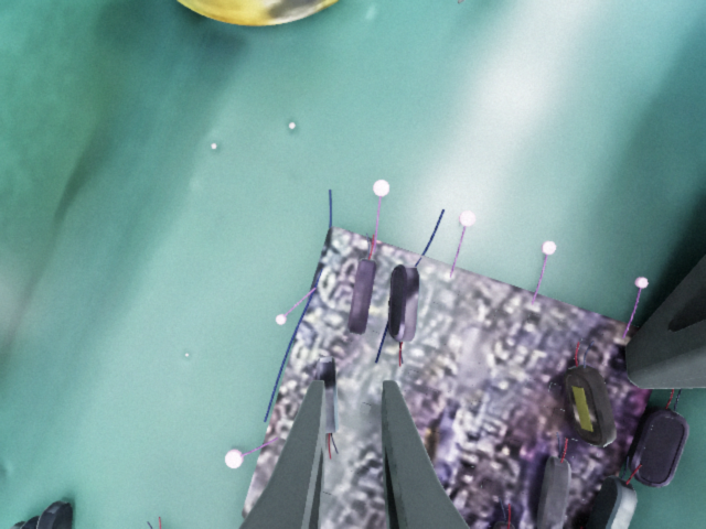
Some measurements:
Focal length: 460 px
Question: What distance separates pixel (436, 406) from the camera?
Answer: 13.6 centimetres.

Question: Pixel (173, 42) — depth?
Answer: 14.2 centimetres.

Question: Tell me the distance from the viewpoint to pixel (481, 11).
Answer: 13.0 centimetres.

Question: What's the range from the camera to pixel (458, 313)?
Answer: 13.4 centimetres.

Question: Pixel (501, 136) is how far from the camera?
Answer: 13.2 centimetres.

